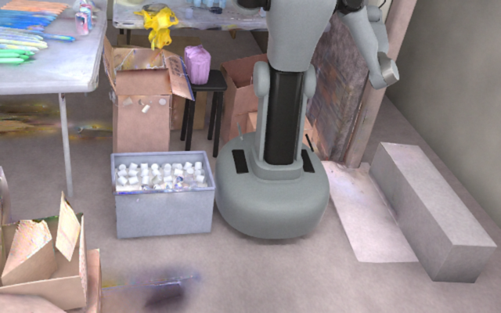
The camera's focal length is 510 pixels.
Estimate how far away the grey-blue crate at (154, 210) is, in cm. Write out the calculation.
Actual size ~ 43.3 cm
Opposite edges: (115, 196), (215, 189)
Apparent size = sqrt((215 - 115)**2 + (196 - 189)**2) = 100 px
Distance = focal length * actual size / apparent size = 510 * 43.3 / 100 = 220.8 cm
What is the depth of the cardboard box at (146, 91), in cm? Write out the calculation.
Actual size ~ 38.3 cm
Opposite edges: (109, 96), (190, 87)
Apparent size = sqrt((190 - 109)**2 + (96 - 87)**2) = 81 px
Distance = focal length * actual size / apparent size = 510 * 38.3 / 81 = 241.1 cm
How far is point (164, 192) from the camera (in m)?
2.211
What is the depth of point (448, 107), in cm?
317.2
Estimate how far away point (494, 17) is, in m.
2.776
